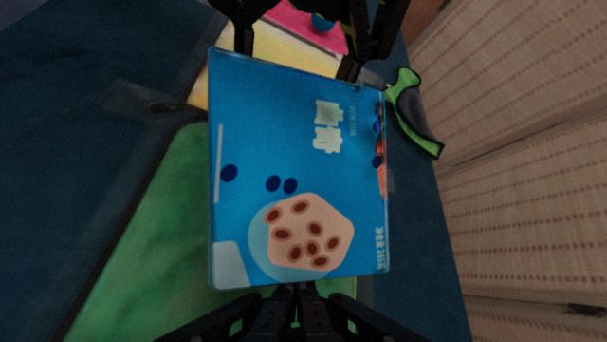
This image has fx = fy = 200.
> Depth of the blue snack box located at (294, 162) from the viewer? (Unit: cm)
Approximately 14.6 cm
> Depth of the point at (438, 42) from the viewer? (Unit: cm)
Approximately 73.1 cm
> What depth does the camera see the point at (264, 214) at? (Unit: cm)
Approximately 13.4 cm
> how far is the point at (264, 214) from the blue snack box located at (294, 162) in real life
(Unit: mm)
Approximately 42 mm
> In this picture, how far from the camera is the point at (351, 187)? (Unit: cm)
Approximately 16.2 cm
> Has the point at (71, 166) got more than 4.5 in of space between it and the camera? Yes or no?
Yes
